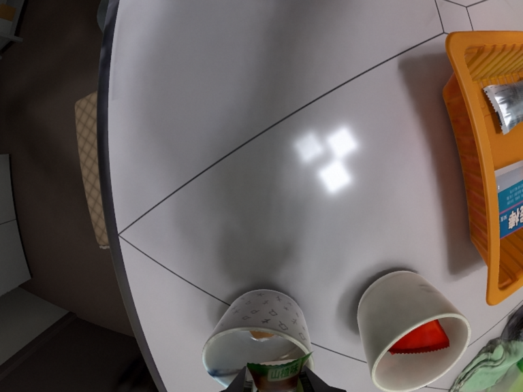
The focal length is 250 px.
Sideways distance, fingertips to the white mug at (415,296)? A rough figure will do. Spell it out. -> Right by ten centimetres
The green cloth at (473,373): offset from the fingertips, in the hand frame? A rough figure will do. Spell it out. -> Right by twenty-eight centimetres; down by fifteen centimetres; forward by ten centimetres
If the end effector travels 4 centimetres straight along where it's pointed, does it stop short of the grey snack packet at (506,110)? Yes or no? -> No
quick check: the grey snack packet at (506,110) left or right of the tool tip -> Right
